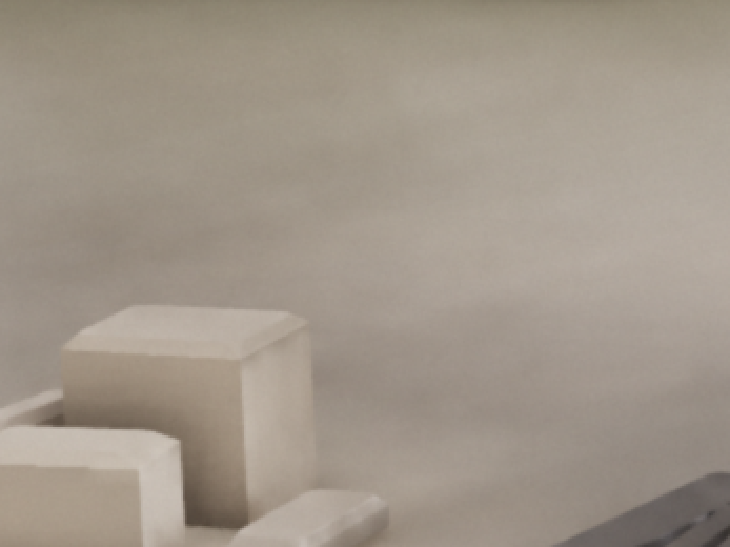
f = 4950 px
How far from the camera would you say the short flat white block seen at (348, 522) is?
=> 438 millimeters
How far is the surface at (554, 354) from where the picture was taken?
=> 513 millimeters
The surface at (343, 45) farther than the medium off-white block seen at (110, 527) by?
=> 282 millimeters
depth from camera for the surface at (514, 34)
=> 717 millimeters
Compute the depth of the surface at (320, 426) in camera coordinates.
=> 487 millimeters
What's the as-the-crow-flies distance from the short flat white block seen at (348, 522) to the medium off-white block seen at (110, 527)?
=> 22 millimeters
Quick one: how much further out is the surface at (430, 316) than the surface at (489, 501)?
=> 79 millimeters
